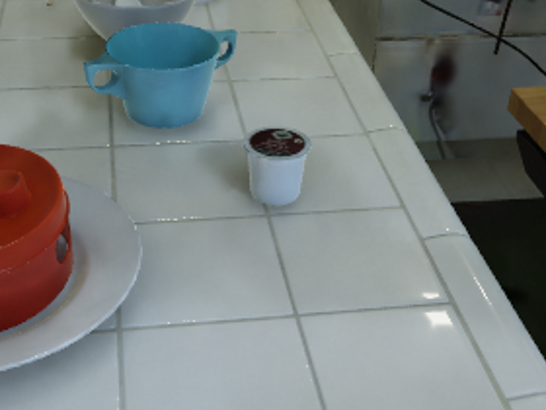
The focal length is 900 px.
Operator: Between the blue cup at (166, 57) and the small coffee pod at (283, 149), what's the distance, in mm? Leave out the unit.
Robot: 204
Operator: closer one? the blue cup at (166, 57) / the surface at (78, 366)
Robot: surface at (78, 366)
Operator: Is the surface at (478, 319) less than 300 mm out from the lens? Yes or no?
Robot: no
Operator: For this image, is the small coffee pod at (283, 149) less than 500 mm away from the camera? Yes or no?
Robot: no
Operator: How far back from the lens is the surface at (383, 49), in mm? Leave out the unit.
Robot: 2253
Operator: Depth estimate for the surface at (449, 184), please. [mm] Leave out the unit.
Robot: 2455
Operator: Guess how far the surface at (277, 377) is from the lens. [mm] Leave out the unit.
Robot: 527
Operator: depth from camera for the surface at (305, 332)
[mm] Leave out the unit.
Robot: 560
